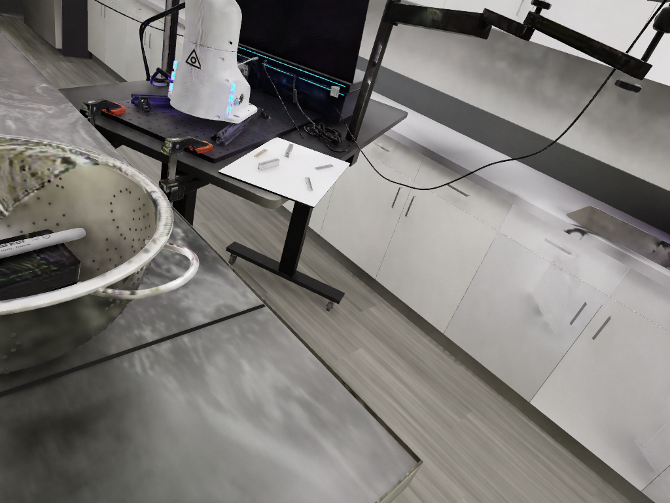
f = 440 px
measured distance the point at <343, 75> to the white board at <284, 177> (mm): 532
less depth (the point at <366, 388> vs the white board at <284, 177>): white board at <284, 177>
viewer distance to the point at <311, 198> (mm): 844
